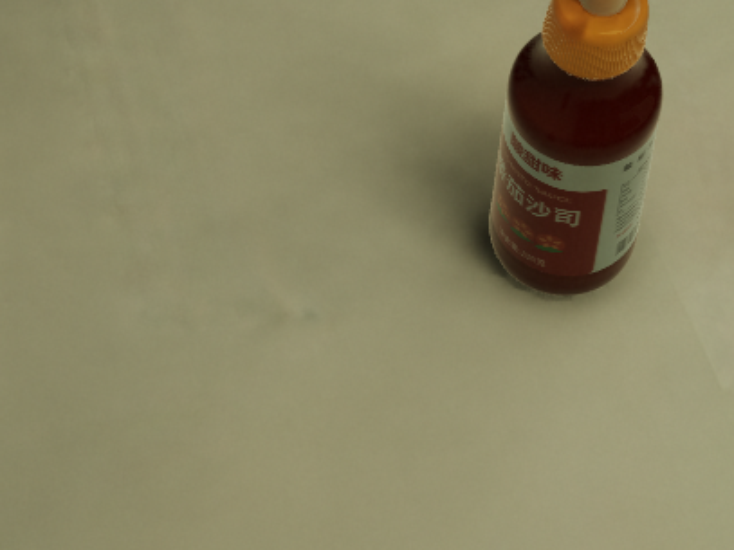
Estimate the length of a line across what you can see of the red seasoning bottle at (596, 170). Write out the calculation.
True size ≈ 5.0 cm
Edges: (498, 157), (649, 178)
Apparent size = sqrt((649 - 498)^2 + (178 - 157)^2) = 152 px
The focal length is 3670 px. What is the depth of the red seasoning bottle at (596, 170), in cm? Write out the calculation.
Distance = focal length * true size / apparent size = 3670 * 5.0 / 152 = 120.7 cm
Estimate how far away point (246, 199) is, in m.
1.249
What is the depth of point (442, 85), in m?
1.281
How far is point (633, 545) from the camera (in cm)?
119.0
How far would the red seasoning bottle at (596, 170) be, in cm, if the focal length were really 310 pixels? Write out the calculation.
Distance = focal length * true size / apparent size = 310 * 5.0 / 152 = 10.2 cm
